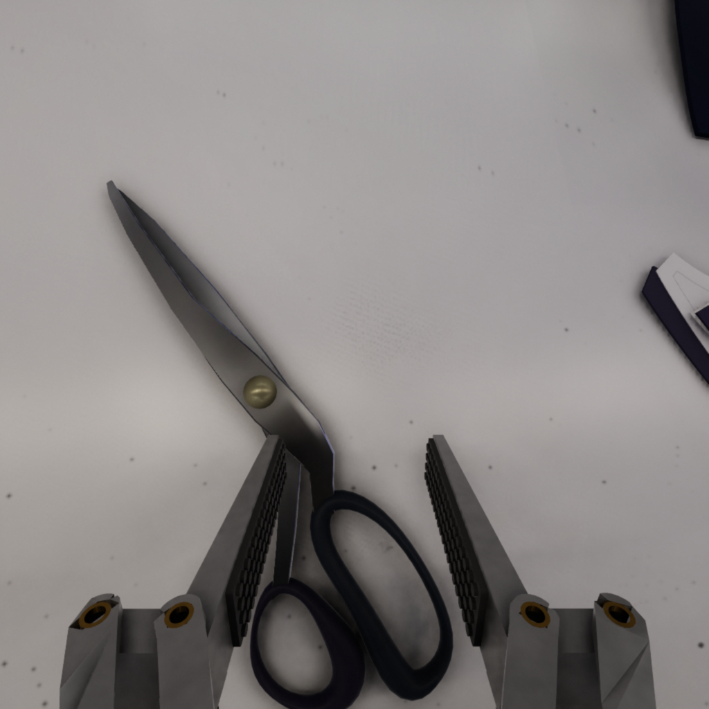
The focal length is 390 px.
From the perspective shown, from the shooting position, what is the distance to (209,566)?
4.04 inches

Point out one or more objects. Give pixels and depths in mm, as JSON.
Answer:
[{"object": "black scissors", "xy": [243, 350], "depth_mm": 192}]

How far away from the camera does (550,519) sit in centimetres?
20.6

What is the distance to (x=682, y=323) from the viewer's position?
239 mm

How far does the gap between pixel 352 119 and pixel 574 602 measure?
0.990ft

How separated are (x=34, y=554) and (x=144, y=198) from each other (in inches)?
7.30

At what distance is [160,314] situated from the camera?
0.677ft

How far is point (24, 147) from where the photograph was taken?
218 millimetres

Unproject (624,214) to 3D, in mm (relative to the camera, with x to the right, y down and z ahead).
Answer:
(178, -92, 256)

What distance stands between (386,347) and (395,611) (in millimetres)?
131

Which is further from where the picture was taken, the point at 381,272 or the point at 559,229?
the point at 559,229

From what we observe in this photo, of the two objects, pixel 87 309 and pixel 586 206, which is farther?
pixel 586 206

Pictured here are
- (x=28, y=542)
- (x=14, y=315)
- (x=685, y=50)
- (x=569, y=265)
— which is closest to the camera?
(x=28, y=542)

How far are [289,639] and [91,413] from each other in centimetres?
14.3

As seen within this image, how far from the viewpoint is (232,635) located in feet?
0.333

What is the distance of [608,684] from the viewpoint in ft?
0.243

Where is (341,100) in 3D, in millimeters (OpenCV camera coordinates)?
(-8, -163, 250)

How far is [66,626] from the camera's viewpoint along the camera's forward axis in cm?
17.1
